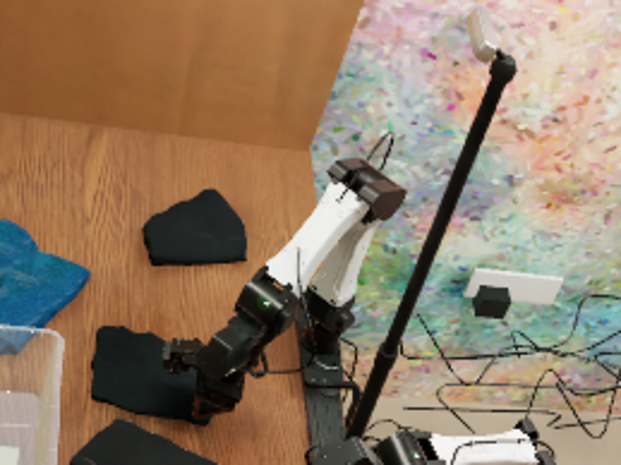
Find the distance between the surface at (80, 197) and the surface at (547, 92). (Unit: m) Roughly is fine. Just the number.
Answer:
1.0
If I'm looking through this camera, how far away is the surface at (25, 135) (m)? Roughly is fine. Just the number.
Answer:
2.8
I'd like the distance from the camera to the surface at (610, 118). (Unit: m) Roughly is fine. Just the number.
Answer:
3.0
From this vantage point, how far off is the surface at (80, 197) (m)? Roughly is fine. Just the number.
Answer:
2.7
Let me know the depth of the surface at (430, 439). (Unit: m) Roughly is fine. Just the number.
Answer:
2.0
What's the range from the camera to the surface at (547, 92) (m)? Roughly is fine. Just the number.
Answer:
2.9
